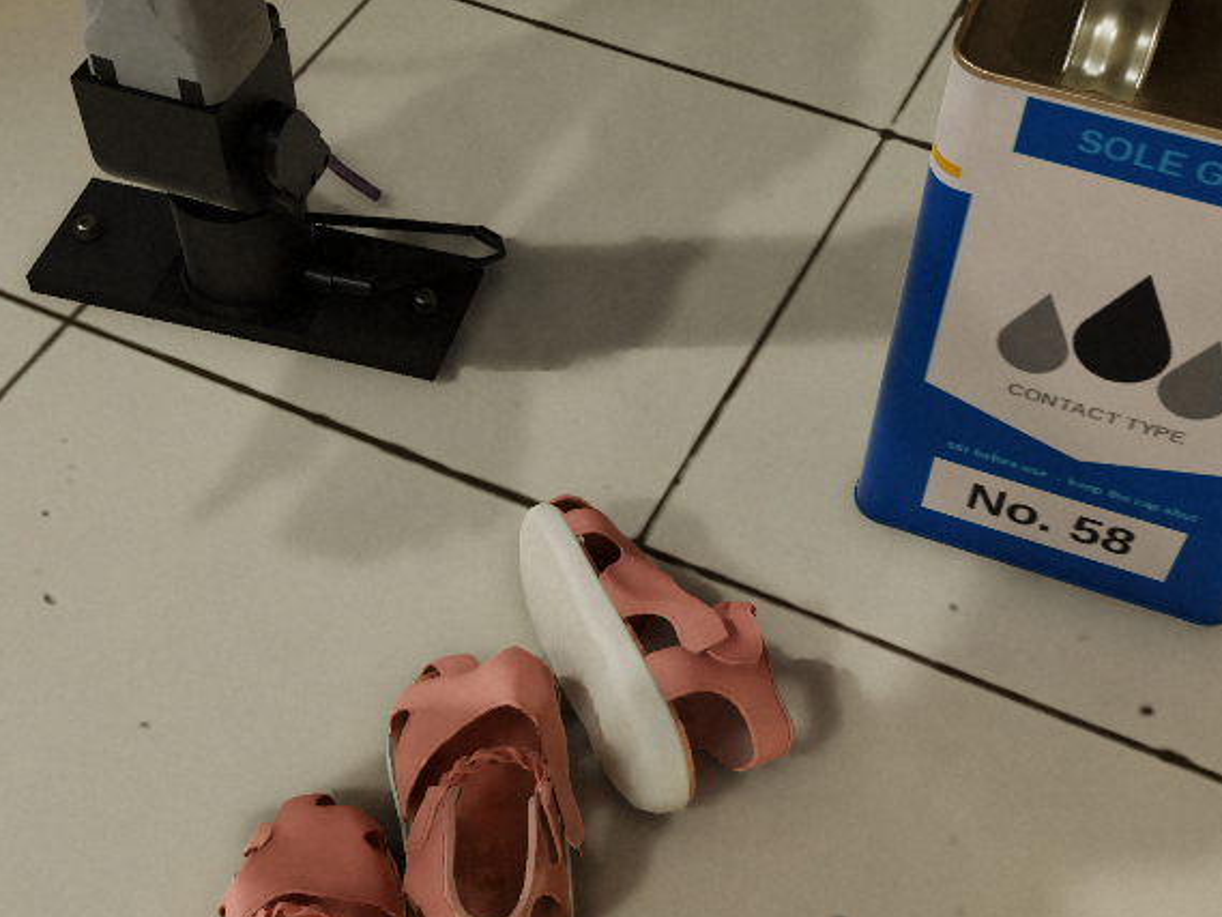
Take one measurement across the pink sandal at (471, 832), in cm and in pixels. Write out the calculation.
Actual size ≈ 6.5 cm
Endpoints: (403, 840), (581, 820)
Apparent size = √((581 - 403)² + (840 - 820)²) = 179 px
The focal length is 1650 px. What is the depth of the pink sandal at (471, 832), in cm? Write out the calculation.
Depth = focal length · actual size / apparent size = 1650 · 6.5 / 179 = 59.9 cm
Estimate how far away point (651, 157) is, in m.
0.863
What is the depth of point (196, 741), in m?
0.666
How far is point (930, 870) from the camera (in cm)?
63.5
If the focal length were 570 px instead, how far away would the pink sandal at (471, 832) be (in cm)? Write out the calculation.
Depth = focal length · actual size / apparent size = 570 · 6.5 / 179 = 20.7 cm
